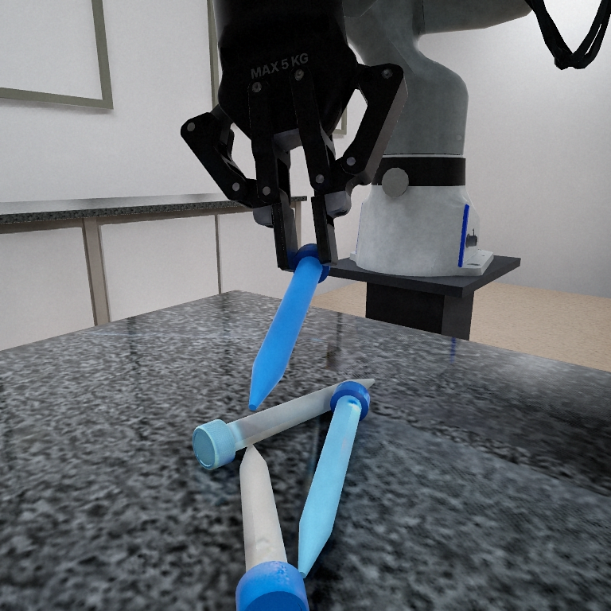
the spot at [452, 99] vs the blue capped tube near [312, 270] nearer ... the blue capped tube near [312, 270]
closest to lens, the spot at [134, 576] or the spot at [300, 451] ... the spot at [134, 576]
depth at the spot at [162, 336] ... 40.4 centimeters
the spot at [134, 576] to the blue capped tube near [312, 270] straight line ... 15.7 centimeters
